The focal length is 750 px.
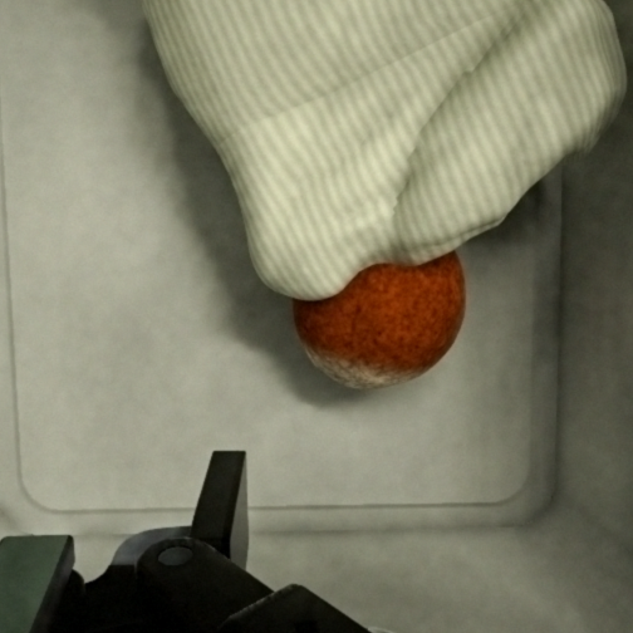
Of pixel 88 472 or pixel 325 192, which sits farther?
pixel 88 472

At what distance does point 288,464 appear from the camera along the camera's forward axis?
356mm

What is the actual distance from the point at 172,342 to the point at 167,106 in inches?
4.24

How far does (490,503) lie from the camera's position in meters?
0.36

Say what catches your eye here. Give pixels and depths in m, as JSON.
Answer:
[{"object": "reddish-orange round toy", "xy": [393, 335], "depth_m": 0.283}]

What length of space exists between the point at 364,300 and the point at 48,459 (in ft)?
0.58

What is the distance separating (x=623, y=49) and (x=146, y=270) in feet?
0.72

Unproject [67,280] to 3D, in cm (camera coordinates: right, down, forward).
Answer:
(-11.5, -1.7, 34.7)

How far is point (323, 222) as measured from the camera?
266 millimetres

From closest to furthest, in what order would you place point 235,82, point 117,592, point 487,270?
point 117,592 < point 235,82 < point 487,270

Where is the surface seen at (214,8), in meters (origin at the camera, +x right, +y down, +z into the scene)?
(-0.035, -0.104, 0.253)

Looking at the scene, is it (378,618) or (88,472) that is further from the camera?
(88,472)

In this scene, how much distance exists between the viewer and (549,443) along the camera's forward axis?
358 mm

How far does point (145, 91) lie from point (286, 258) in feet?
0.41

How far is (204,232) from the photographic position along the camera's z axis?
345 mm

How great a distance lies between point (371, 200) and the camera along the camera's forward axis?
0.871 feet

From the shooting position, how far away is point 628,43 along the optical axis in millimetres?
277

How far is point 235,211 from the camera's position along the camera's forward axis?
0.34 meters
